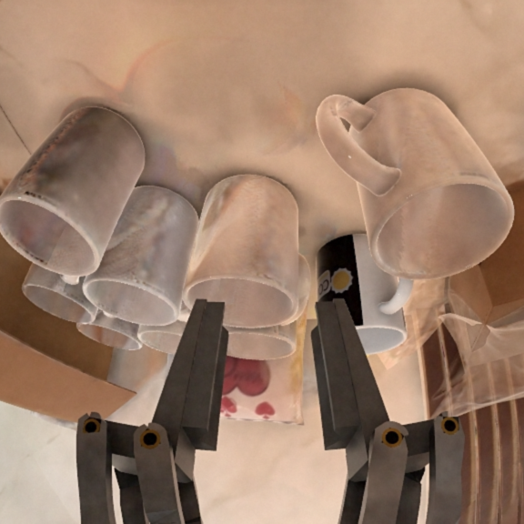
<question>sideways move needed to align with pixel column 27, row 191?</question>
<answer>Left by 4.9in.</answer>
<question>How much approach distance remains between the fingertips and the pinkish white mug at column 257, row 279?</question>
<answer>About 1.7in.</answer>
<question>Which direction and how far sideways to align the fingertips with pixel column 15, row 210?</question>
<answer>Left by 6.8in.</answer>
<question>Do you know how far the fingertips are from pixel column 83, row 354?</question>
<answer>About 14.4in.</answer>
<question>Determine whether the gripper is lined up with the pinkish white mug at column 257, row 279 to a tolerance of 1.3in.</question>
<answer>Yes.</answer>
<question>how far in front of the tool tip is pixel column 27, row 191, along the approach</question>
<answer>About 1.1in.</answer>
